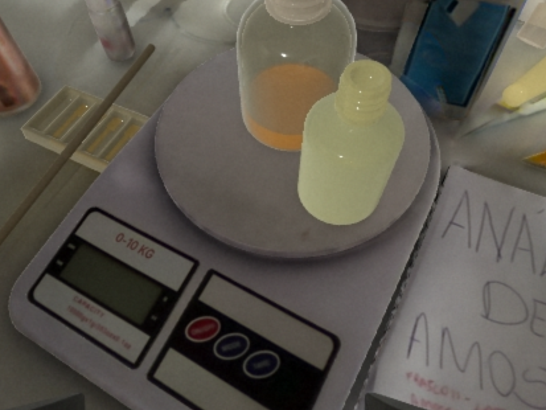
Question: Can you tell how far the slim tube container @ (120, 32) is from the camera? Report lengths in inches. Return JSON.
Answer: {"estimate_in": 12}

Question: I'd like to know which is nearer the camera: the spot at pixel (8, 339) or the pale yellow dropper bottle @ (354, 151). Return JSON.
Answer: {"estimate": "pale yellow dropper bottle @ (354, 151)"}

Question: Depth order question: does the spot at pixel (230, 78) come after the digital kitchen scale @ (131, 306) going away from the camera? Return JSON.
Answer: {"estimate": true}

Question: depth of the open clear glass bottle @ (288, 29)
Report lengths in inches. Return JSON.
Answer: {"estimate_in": 7}

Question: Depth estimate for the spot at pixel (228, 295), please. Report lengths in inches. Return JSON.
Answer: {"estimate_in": 8}

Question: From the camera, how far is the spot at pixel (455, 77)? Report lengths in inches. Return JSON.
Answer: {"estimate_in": 10}

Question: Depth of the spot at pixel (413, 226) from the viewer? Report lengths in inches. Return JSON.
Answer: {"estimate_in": 8}

